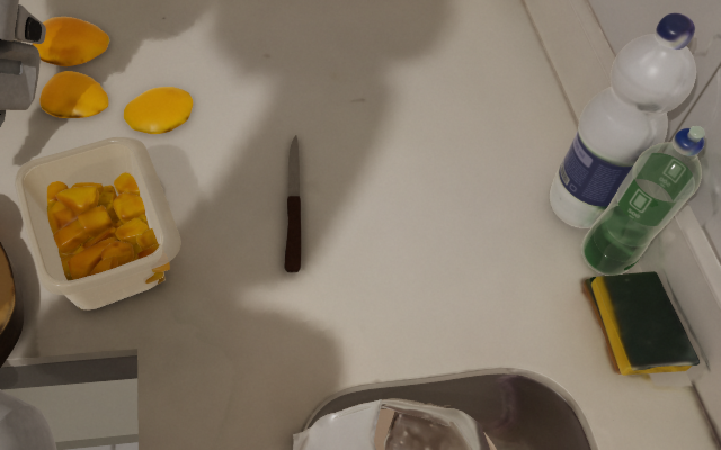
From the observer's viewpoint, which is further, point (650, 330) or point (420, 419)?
point (650, 330)

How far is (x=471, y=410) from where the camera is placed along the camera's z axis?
83.6cm

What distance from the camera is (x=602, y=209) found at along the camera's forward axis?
2.681ft

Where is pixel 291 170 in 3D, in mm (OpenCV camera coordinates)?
(-84, -66, 872)

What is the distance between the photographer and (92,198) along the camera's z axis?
75.6 centimetres

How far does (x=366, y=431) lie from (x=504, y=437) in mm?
266

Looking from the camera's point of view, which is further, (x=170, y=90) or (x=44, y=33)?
(x=170, y=90)

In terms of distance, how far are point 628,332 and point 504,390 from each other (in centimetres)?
14.9

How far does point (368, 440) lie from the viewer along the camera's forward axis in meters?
0.663

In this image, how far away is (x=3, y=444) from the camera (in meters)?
0.308

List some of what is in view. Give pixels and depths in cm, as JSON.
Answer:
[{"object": "diced mango", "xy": [124, 232], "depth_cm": 76.0}, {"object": "knife", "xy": [290, 267], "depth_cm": 79.3}, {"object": "green dish soap bottle", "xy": [648, 210], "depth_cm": 71.4}]

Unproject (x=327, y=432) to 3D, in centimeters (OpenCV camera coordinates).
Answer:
(-3.1, 19.1, 65.9)

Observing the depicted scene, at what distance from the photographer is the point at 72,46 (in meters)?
0.946

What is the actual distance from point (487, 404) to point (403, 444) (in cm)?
18.7

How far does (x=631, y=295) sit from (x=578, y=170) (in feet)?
0.480

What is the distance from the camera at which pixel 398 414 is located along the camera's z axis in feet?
2.233

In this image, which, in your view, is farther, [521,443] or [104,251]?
[521,443]

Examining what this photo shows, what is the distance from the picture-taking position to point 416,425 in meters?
0.676
